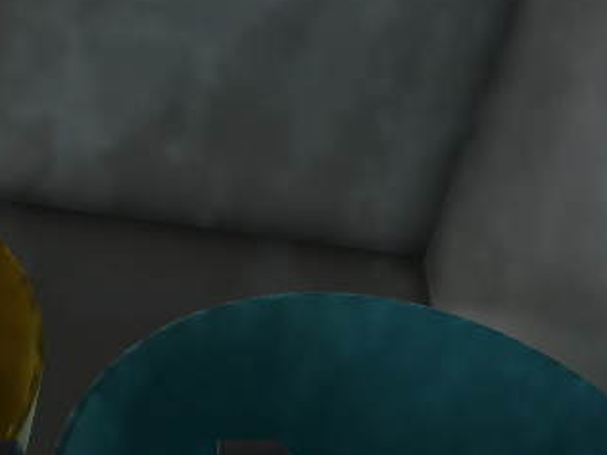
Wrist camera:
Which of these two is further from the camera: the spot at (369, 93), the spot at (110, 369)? The spot at (369, 93).
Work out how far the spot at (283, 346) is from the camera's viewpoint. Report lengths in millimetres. Around 163 mm.
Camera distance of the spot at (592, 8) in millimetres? Around 222 mm.
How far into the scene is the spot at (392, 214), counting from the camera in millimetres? Around 307 mm.
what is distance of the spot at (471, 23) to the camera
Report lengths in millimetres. Around 276 mm.
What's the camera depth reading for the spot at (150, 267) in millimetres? Around 290 mm.
